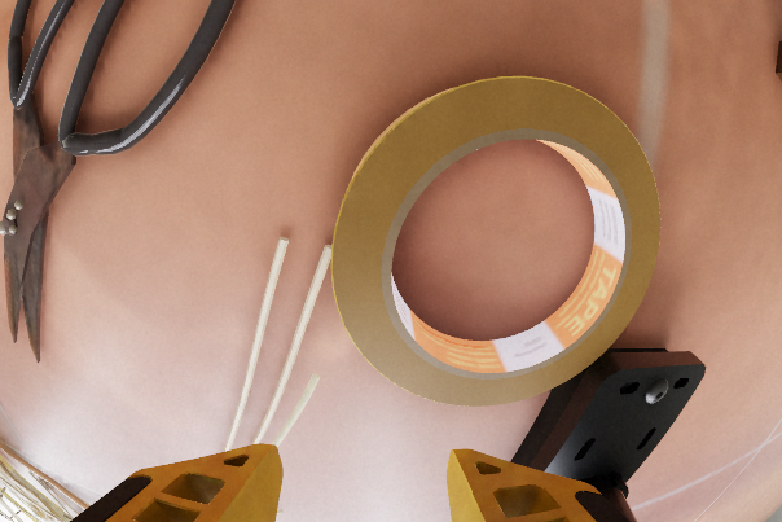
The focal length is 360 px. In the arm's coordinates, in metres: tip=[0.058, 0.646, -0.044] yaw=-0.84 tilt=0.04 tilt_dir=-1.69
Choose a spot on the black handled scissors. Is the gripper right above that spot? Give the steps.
Black handled scissors: pixel (42, 165)
Spot straight below the gripper: (364, 351)
Offset right in the image ≈ -0.123 m
Offset up in the image ≈ 0.079 m
Image right, in the arm's axes = (cos(yaw), sin(yaw)) = (cos(-0.84), sin(-0.84)) = (0.667, -0.745)
Image up, in the arm's axes = (-sin(yaw), cos(yaw)) = (0.745, 0.667)
Move = offset right * image right + offset up * image up = -0.123 * (0.667, -0.745) + 0.079 * (0.745, 0.667) = (-0.023, 0.144) m
Goal = tip + move = (0.058, 0.646) + (-0.023, 0.144) = (0.035, 0.790) m
Distance to move = sqrt((-0.023)^2 + 0.144^2) = 0.146 m
Lined up (within 0.02 m)? 0.146 >= 0.02, so no
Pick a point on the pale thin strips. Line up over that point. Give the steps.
Pale thin strips: pixel (279, 249)
Spot straight below the gripper: (364, 351)
Offset right in the image ≈ -0.026 m
Offset up in the image ≈ 0.042 m
Image right, in the arm's axes = (cos(yaw), sin(yaw)) = (cos(-0.84), sin(-0.84)) = (0.667, -0.745)
Image up, in the arm's axes = (-sin(yaw), cos(yaw)) = (0.745, 0.667)
Move = offset right * image right + offset up * image up = -0.026 * (0.667, -0.745) + 0.042 * (0.745, 0.667) = (0.014, 0.047) m
Goal = tip + move = (0.058, 0.646) + (0.014, 0.047) = (0.072, 0.693) m
Distance to move = sqrt(0.014^2 + 0.047^2) = 0.049 m
Lined up before moving (within 0.02 m)? 0.049 >= 0.02, so no
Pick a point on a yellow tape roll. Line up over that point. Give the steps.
Yellow tape roll: pixel (377, 227)
Spot straight below the gripper: (364, 351)
Offset right in the image ≈ 0.005 m
Offset up in the image ≈ 0.053 m
Image right, in the arm's axes = (cos(yaw), sin(yaw)) = (cos(-0.84), sin(-0.84)) = (0.667, -0.745)
Image up, in the arm's axes = (-sin(yaw), cos(yaw)) = (0.745, 0.667)
Move = offset right * image right + offset up * image up = 0.005 * (0.667, -0.745) + 0.053 * (0.745, 0.667) = (0.043, 0.032) m
Goal = tip + move = (0.058, 0.646) + (0.043, 0.032) = (0.101, 0.678) m
Distance to move = sqrt(0.043^2 + 0.032^2) = 0.054 m
Lined up before moving (within 0.02 m)? 0.054 >= 0.02, so no
